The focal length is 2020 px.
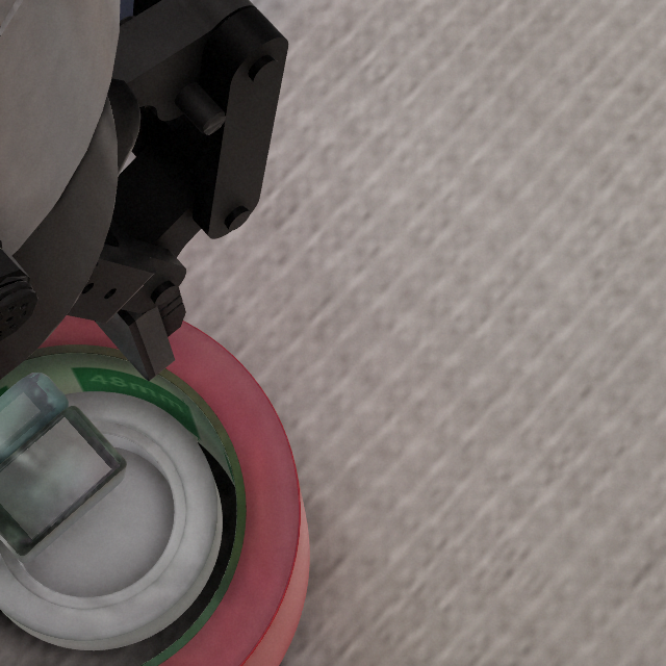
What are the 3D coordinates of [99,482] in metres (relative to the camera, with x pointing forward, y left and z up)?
(0.437, 0.051, -0.032)

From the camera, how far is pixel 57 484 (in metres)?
0.436

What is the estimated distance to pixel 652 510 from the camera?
19.15 inches

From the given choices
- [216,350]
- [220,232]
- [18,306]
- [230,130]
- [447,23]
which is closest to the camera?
[18,306]

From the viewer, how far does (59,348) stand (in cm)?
45.8

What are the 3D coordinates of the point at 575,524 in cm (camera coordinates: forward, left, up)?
(48.6, -5.9, -4.6)

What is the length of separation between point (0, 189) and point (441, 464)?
28.8 cm

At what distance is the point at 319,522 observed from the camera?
1.601ft

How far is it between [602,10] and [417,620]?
169mm

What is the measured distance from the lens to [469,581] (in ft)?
1.582

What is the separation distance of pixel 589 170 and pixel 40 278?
280 millimetres

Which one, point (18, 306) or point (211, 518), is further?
point (211, 518)

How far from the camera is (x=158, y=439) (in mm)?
480

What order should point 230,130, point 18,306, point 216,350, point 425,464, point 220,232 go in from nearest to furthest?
point 18,306 < point 230,130 < point 220,232 < point 216,350 < point 425,464

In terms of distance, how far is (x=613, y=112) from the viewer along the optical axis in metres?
0.521

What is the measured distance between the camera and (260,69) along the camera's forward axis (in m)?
0.316

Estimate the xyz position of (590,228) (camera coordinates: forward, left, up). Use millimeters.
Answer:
(511, -65, 26)

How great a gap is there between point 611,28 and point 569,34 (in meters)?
0.011

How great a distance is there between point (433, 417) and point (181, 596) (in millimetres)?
77

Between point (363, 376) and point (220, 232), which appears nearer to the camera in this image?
point (220, 232)

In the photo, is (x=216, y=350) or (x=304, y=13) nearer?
(x=216, y=350)

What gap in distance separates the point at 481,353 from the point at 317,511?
2.24 inches

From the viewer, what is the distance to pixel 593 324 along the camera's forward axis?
502 millimetres
